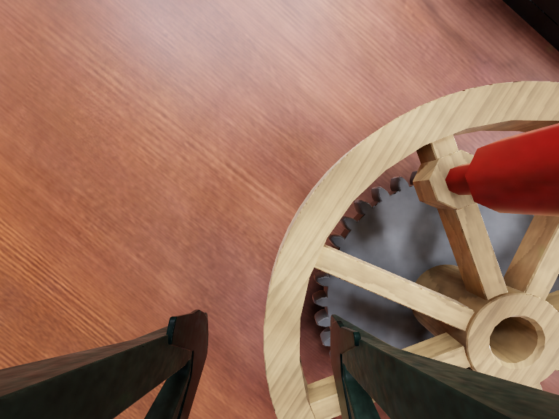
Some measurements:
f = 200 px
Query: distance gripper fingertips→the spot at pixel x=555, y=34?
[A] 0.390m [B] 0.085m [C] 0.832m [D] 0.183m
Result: [D] 0.183m
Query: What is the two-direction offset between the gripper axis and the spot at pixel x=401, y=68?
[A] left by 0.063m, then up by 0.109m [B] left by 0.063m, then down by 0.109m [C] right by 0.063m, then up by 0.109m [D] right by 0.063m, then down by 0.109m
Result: [C] right by 0.063m, then up by 0.109m
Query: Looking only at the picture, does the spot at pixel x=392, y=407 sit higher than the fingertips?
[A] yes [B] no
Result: [B] no
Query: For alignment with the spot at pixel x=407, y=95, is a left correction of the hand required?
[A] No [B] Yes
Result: [A] No
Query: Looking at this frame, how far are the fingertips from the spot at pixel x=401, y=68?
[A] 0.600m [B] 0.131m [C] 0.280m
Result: [B] 0.131m
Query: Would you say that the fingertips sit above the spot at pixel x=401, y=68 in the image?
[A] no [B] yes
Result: [A] no
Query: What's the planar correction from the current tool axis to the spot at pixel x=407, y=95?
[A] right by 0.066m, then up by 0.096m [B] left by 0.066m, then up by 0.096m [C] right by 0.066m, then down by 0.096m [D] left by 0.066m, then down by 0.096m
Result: [A] right by 0.066m, then up by 0.096m
